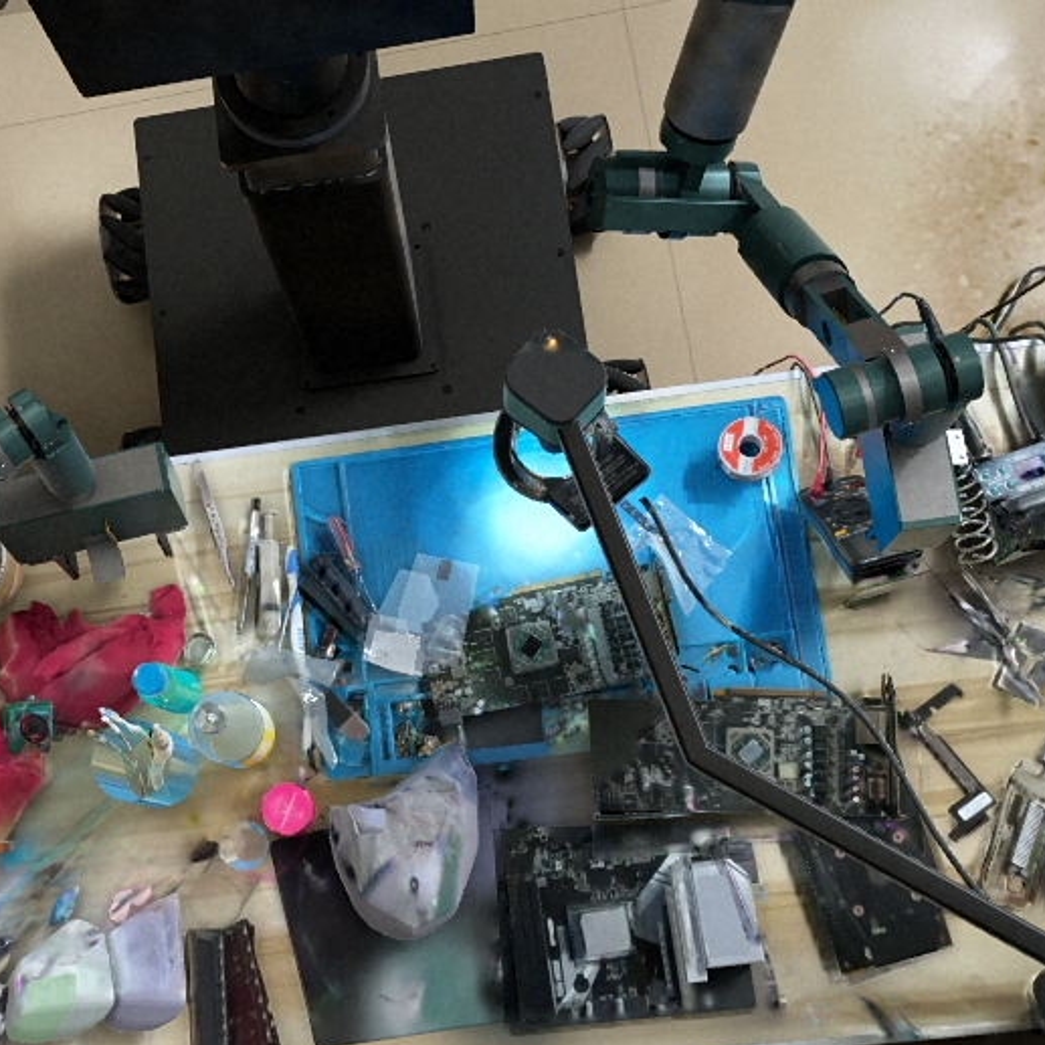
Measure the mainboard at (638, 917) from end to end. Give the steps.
Real size ≈ 20.9 cm
Edges: (509, 929), (755, 908)
Apparent size = √((755 - 509)² + (929 - 908)²) = 247 px
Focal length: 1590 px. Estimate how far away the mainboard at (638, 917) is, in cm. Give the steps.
Distance = focal length × real size / apparent size = 1590 × 20.9 / 247 = 134.5 cm
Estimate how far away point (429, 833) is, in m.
1.369
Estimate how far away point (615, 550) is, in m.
1.061
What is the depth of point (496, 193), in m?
2.029
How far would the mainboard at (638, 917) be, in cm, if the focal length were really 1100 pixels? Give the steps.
Distance = focal length × real size / apparent size = 1100 × 20.9 / 247 = 93.1 cm
